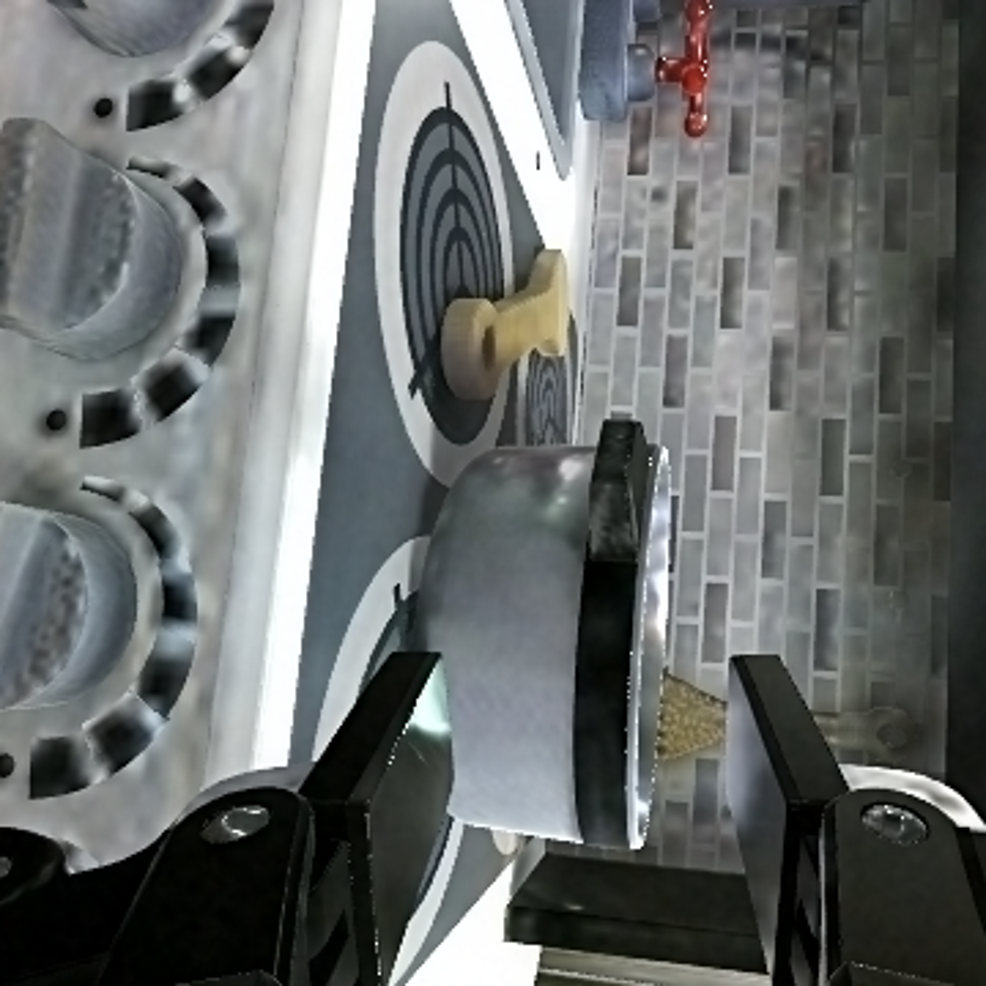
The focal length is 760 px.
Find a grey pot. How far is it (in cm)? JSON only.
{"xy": [535, 694], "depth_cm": 18.2}
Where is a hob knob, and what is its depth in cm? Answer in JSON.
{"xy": [61, 579], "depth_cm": 14.3}
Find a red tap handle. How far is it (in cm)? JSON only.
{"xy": [666, 67], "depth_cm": 37.5}
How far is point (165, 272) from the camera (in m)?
0.16
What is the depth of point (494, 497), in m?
0.20
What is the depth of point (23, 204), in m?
0.14
